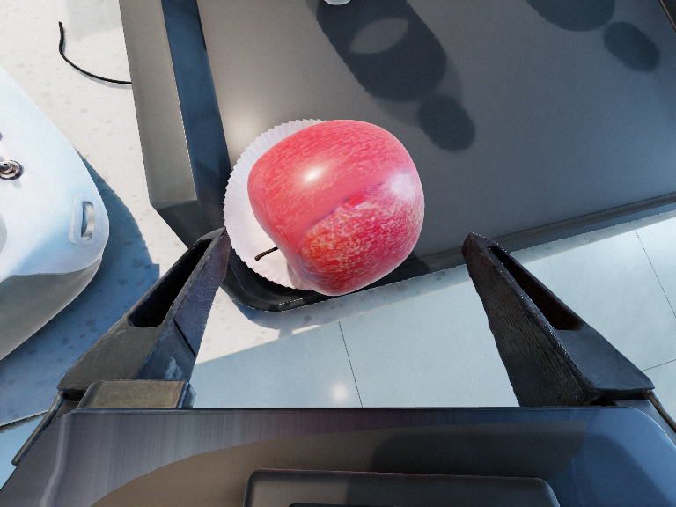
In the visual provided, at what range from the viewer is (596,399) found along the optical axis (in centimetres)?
6.8

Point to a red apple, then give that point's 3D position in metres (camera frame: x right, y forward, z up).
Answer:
(343, 217), at (0.002, 0.102, 0.013)

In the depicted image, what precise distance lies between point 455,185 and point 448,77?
8.2 centimetres

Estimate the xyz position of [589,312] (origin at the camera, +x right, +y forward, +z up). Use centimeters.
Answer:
(91.7, 104.4, -21.4)

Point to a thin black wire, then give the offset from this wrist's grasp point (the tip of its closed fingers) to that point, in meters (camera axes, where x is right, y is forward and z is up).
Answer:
(111,80), offset (-0.158, 0.070, 0.111)

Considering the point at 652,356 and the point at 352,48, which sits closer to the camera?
the point at 352,48

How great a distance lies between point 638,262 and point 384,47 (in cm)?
142.6

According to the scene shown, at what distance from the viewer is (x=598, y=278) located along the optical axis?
3.505 ft

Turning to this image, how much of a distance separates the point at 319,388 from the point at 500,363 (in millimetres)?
635

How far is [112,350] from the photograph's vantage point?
68 millimetres

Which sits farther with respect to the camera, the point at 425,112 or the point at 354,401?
the point at 354,401

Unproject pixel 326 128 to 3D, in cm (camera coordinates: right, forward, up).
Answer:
(-0.5, 11.4, 5.0)

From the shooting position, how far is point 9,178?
0.394ft

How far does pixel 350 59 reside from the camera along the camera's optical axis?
0.204 meters

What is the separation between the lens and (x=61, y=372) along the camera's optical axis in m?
0.164

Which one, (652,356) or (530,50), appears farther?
(652,356)

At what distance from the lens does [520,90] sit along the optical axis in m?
0.206

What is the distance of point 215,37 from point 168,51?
0.053 metres

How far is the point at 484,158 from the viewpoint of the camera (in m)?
0.195
